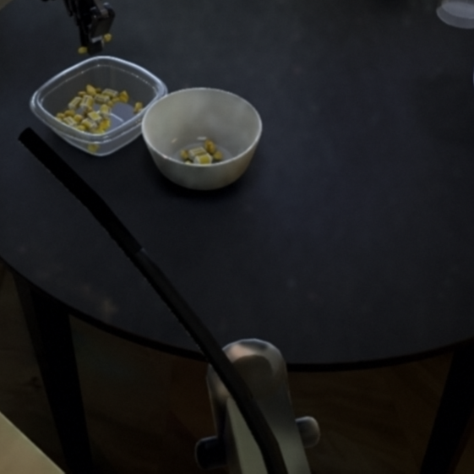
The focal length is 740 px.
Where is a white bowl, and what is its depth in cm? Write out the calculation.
Position in the image: (229, 134)
Endpoints: (144, 114), (251, 157)
Size in the image = sqrt((251 - 144)^2 + (157 - 114)^2) = 115 px
Physical size: about 16.0 cm
Distance = focal length * physical size / size in the image = 740 * 16.0 / 115 = 103.0 cm
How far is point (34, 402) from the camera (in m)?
1.577
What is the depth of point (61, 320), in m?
1.147
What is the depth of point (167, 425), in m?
1.539
